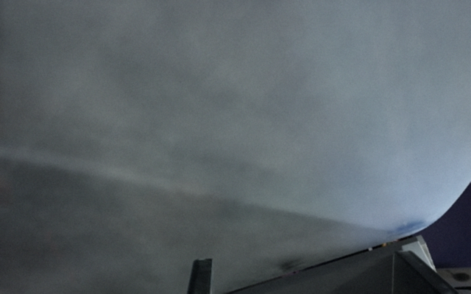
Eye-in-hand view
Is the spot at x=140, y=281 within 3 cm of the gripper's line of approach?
no

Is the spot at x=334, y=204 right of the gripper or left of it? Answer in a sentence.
Compared with the jaws, the spot at x=334, y=204 is off to the right.

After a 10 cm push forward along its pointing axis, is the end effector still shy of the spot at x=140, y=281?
no

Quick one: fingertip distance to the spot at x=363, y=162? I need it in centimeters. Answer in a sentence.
The spot at x=363, y=162 is located 5.0 cm from the end effector's fingertips.

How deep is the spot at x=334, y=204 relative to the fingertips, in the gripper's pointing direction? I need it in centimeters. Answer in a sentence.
In the gripper's forward direction, the gap from the tips to the spot at x=334, y=204 measures 2.4 cm.

